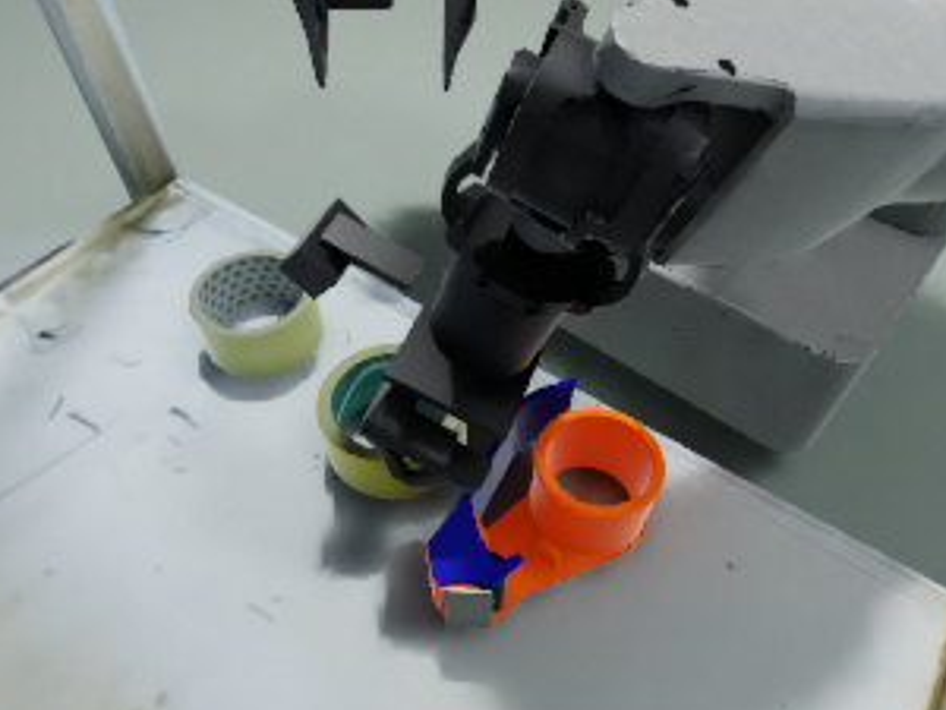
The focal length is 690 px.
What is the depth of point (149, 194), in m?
0.634
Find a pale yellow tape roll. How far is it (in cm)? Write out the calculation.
Location: (216, 295)
Opposite edges: (228, 256), (286, 371)
Size in the image = √((286 - 228)² + (371 - 256)²) = 129 px
Physical size ≈ 9.9 cm
Distance from the camera = focal length · physical size / size in the image = 690 · 9.9 / 129 = 53.0 cm
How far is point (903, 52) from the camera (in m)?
0.255
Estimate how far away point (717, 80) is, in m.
0.215
